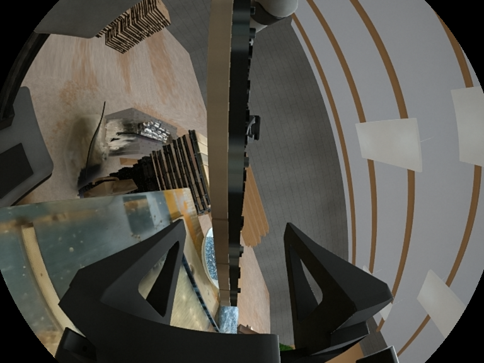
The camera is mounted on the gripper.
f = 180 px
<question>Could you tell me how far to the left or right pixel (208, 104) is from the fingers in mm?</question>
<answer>13 to the left</answer>
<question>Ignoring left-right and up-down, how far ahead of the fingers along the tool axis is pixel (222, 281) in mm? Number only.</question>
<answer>8</answer>
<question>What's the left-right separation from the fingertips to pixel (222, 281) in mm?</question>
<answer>16 to the left</answer>
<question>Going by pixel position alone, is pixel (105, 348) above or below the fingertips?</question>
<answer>below</answer>
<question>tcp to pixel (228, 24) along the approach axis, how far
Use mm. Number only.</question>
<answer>10</answer>
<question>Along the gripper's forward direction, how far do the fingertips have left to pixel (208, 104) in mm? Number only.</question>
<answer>10</answer>
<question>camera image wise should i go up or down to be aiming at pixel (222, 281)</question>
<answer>down</answer>
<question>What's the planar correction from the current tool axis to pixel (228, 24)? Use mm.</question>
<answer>2 to the left, 120 up</answer>
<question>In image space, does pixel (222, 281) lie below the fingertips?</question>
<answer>yes</answer>
